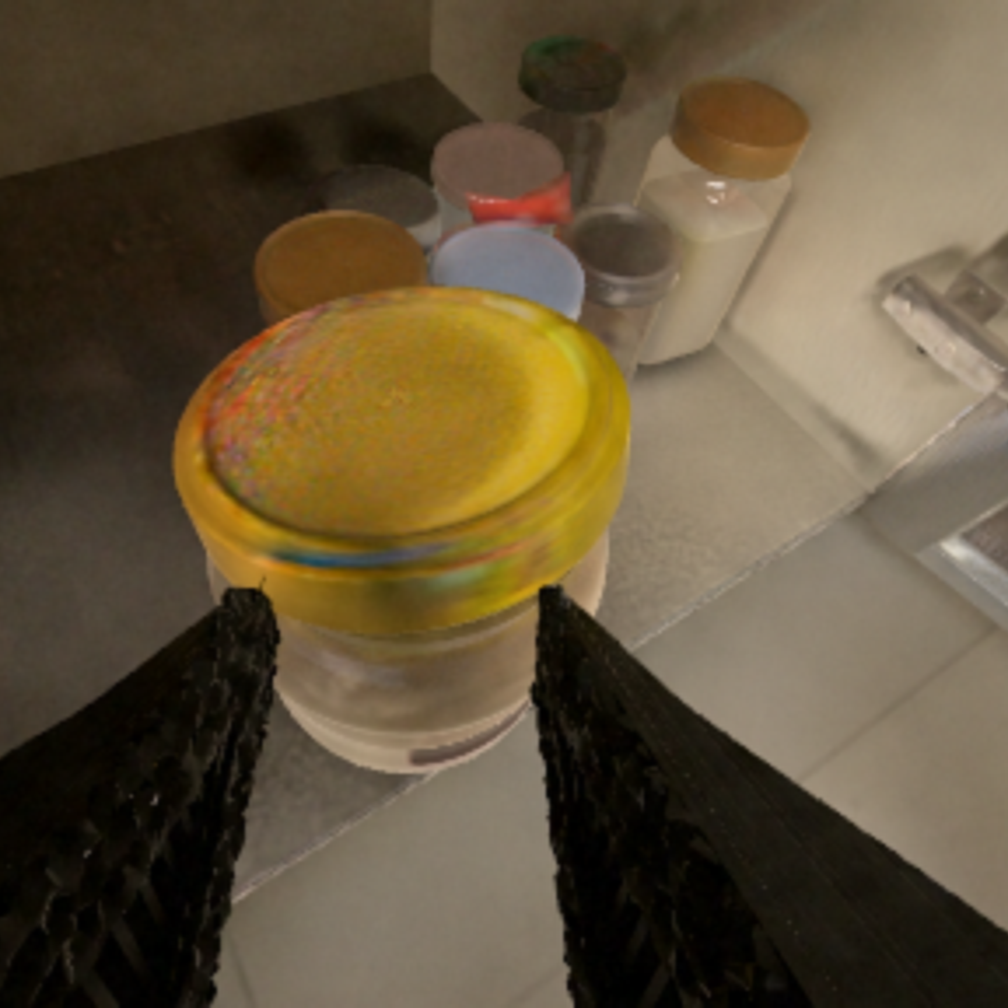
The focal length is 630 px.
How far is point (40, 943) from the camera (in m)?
0.042
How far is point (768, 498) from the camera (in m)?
0.363
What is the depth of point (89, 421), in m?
0.364
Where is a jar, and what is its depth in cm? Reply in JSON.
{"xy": [673, 187], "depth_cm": 32.4}
